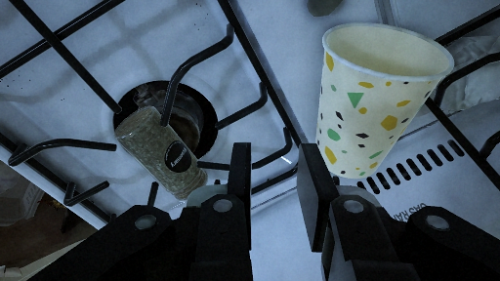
Based on the wrist camera, what up or down move of the end effector aligns it with the container at (x=172, y=165)?
=> down 7.3 cm
hmm, the speckled cream cup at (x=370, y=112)... left of my hand or right?
=> right
How far are the gripper fingertips from the black stove grate at (x=171, y=94)?
=> about 13.7 cm
How far past the fingertips, in the pointing direction, is pixel (x=355, y=108)?
=> about 9.8 cm
Which way should I jog the tool to line it up with the container at (x=172, y=165), left or right?
=> left
Am I closer to pixel (x=298, y=122) or to pixel (x=163, y=87)?
=> pixel (x=298, y=122)
In this picture, pixel (x=355, y=108) is left of the gripper or right?
=> right
Measured only along the gripper's pointing direction, how far away from the fingertips is the speckled cream cup?
=> about 9.3 cm
